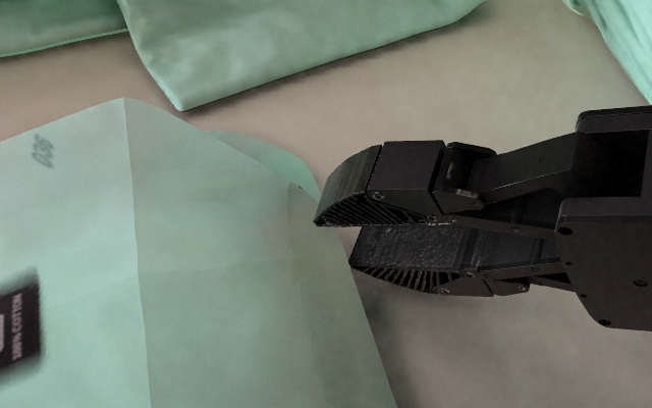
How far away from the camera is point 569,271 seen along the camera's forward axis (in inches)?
10.79

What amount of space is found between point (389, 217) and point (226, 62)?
24.7 centimetres

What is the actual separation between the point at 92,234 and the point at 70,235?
0.044 feet

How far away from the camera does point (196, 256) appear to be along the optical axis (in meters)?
0.339

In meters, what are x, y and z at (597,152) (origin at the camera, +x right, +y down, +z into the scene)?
(0.100, -0.019, 0.260)

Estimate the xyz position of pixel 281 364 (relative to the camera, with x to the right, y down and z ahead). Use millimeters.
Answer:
(-19, 69, 302)

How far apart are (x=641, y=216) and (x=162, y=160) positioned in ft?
0.827

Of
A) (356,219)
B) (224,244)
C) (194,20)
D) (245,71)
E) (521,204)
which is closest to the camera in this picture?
(521,204)

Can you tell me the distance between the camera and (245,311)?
12.58 inches

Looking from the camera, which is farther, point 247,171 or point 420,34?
point 420,34

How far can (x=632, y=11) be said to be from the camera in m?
0.519

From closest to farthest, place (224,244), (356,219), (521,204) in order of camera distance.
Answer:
(521,204)
(356,219)
(224,244)

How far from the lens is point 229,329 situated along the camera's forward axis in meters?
0.312

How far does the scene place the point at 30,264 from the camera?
0.350 m

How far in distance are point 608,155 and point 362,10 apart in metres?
0.337

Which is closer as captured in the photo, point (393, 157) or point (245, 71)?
point (393, 157)

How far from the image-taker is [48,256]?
35.1 cm

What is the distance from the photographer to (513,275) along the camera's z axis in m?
0.318

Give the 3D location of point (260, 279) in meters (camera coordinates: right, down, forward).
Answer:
(-0.031, 0.036, 0.331)

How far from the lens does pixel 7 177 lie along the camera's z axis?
15.95 inches

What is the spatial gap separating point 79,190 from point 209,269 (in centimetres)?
10.1

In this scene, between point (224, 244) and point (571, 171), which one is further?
point (224, 244)

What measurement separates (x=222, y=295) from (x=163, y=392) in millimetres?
54
